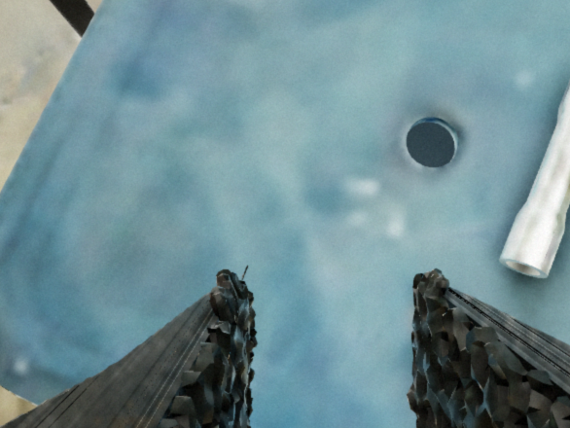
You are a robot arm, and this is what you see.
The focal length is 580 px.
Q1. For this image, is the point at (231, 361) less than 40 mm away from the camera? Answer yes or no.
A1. no

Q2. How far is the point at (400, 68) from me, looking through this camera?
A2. 211 mm

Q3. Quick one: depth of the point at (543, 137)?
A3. 202 mm

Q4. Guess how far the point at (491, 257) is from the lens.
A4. 195 mm

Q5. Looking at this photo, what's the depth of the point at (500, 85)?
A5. 207 mm

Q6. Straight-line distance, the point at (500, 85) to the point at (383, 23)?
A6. 48 mm

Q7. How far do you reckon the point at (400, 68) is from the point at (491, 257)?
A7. 75 mm

